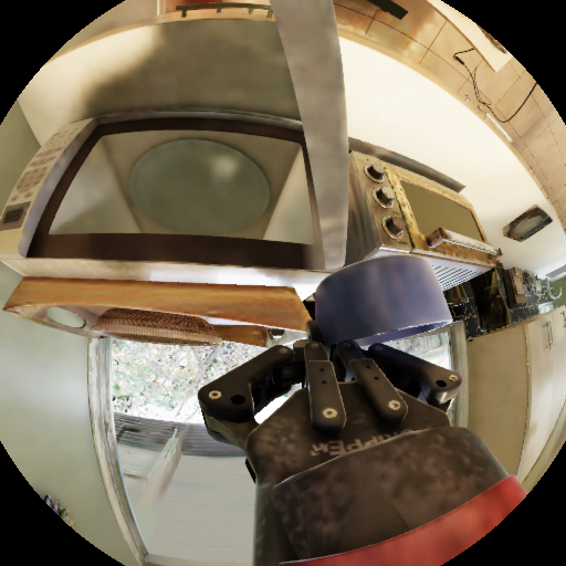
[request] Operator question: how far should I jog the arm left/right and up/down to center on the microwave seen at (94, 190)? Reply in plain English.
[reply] To line the gripper up with the microwave seen at (94, 190), it should move 356 mm to the left and 172 mm up.
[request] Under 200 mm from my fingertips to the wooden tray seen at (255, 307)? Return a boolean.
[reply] True
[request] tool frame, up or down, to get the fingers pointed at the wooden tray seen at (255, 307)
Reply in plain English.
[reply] In the gripper's frame, the vertical direction toward the wooden tray seen at (255, 307) is down.
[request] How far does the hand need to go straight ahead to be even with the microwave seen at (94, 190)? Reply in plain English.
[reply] Along where the gripper points, the separation between its tips and the microwave seen at (94, 190) is 152 mm.
